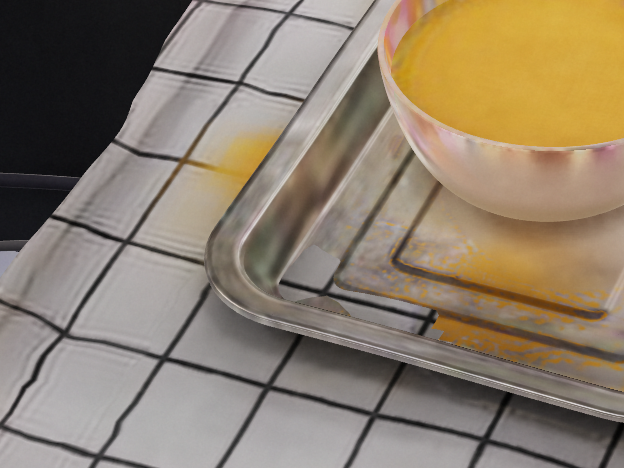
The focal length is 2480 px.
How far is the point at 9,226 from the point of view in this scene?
4.296 ft

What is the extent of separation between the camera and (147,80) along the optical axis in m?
0.942

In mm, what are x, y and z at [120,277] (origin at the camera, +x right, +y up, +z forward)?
(-66, -15, 859)

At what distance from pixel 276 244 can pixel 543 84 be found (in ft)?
0.353

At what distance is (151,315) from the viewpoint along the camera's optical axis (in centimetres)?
84.4

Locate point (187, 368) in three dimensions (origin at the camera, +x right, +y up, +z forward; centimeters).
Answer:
(-4.1, -4.5, 82.3)

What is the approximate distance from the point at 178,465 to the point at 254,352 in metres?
0.056

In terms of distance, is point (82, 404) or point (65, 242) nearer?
point (82, 404)

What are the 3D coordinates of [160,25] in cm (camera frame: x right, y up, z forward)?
(-7.1, 9.8, 117.2)

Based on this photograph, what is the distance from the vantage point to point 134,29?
46.47 inches

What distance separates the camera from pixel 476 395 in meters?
0.804

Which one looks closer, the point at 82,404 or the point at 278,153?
the point at 82,404

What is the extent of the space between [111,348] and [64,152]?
43.4cm

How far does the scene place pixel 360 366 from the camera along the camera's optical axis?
0.819m

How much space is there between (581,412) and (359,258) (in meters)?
0.105

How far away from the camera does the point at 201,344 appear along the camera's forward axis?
2.728 ft

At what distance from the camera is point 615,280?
0.842m

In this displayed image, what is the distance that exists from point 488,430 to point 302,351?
73 millimetres

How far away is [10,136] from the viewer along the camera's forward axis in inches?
49.75

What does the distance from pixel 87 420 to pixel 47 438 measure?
14 millimetres

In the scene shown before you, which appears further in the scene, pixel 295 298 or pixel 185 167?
pixel 185 167
